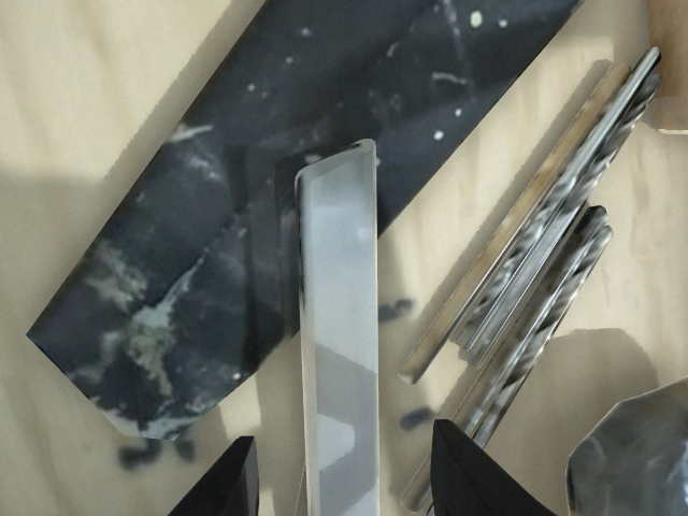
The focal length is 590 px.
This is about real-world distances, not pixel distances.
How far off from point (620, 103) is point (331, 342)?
2.88 inches

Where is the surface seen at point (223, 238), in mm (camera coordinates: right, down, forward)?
(-20, -3, 98)

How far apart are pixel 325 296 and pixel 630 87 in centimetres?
7.3

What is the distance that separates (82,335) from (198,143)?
0.037 metres

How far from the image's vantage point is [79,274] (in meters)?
0.097

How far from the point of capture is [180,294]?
0.323 ft

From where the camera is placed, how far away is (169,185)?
95 millimetres

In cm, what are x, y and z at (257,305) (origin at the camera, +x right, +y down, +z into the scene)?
(-1.5, 0.8, 10.3)

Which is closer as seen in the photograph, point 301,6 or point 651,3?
point 301,6

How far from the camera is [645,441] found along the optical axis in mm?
111

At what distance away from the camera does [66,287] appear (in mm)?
98

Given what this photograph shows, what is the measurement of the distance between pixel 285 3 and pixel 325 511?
0.090 meters

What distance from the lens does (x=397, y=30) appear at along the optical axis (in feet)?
0.315

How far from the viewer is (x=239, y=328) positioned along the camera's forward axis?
0.103 m

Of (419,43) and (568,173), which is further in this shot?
(568,173)

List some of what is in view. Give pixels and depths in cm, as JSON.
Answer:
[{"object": "translucent white strip", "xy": [345, 410], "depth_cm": 10.7}]

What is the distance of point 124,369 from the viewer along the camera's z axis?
10.0cm
